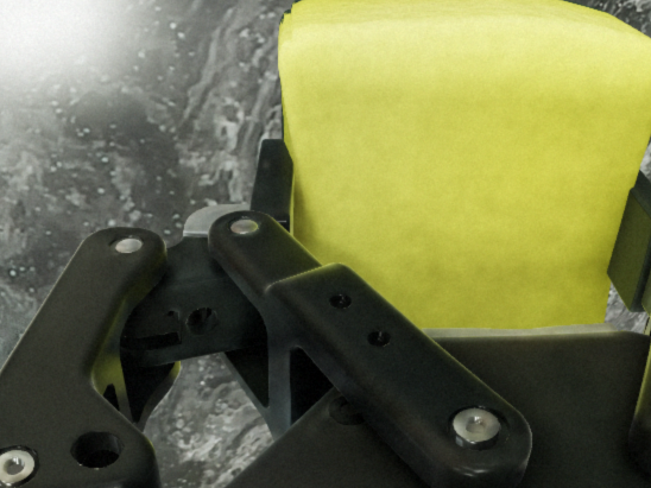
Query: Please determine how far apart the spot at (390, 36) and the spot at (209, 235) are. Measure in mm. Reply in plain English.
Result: The spot at (390, 36) and the spot at (209, 235) are 47 mm apart.
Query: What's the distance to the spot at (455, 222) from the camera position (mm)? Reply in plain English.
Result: From the viewpoint of this photo, the spot at (455, 222) is 142 mm away.
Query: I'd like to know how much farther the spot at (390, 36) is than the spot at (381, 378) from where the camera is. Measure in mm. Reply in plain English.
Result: The front-to-back separation from the spot at (381, 378) back to the spot at (390, 36) is 42 mm.
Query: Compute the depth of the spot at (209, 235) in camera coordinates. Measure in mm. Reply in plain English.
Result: The depth of the spot at (209, 235) is 115 mm.
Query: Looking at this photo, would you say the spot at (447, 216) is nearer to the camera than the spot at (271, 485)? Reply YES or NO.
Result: NO.
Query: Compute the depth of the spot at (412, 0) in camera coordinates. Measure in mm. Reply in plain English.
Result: The camera depth at the spot at (412, 0) is 132 mm.
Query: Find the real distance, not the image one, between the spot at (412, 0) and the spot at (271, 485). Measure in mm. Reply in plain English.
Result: The segment joining the spot at (412, 0) and the spot at (271, 485) has a length of 95 mm.
